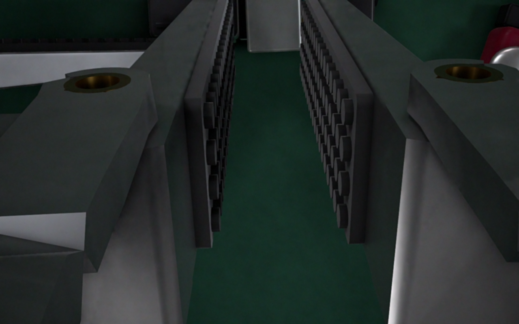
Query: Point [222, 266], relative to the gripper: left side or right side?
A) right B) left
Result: B
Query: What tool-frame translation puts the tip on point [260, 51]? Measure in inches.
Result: left by 0.1 inches, then down by 0.3 inches, then forward by 0.6 inches
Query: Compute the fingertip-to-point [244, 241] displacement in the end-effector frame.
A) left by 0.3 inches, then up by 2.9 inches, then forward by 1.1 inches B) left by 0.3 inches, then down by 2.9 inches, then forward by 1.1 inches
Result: B
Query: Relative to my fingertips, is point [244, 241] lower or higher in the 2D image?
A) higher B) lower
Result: B
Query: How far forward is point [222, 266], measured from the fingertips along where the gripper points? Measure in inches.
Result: 1.0 inches
